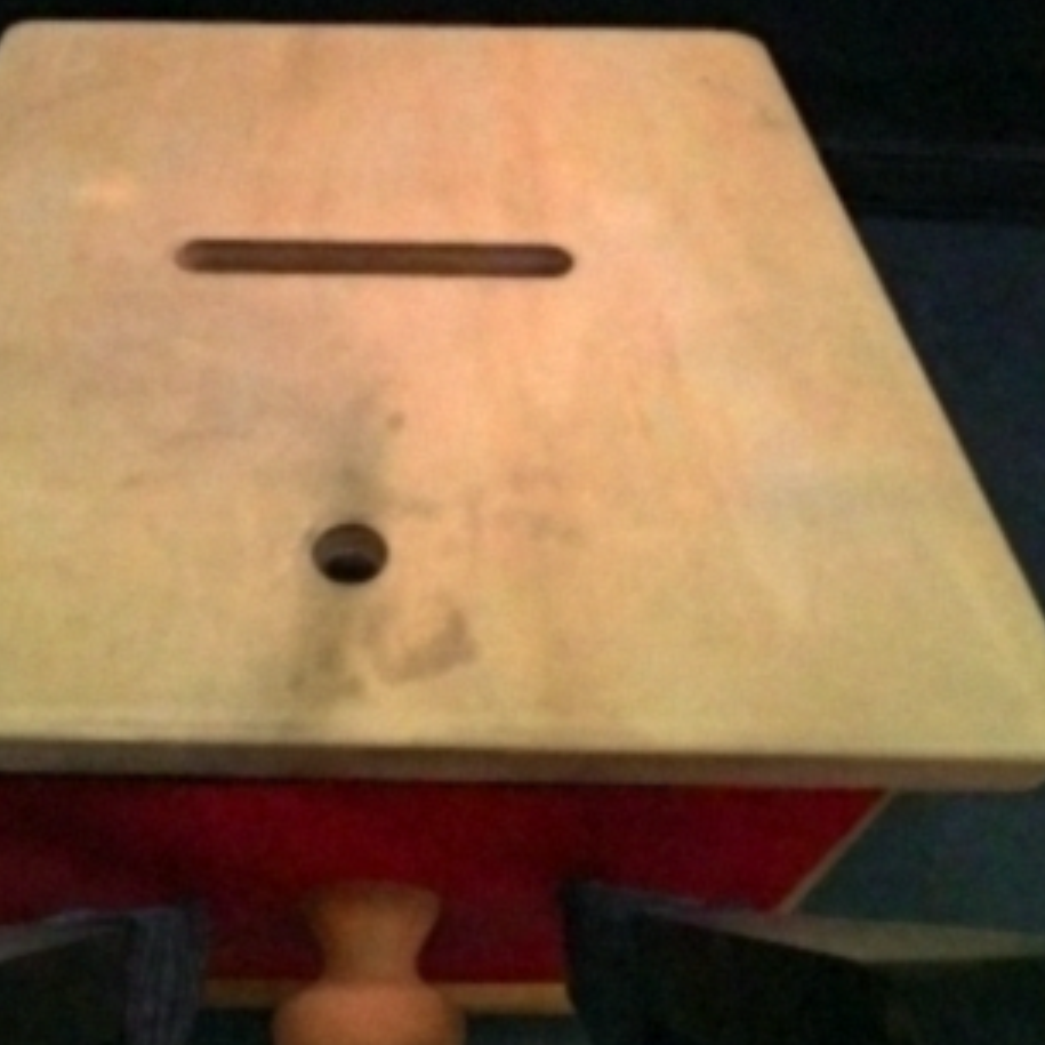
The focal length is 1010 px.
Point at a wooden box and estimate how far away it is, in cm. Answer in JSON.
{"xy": [508, 481], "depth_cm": 12.1}
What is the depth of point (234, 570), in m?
0.112
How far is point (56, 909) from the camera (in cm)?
14.3
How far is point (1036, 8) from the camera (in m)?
0.309
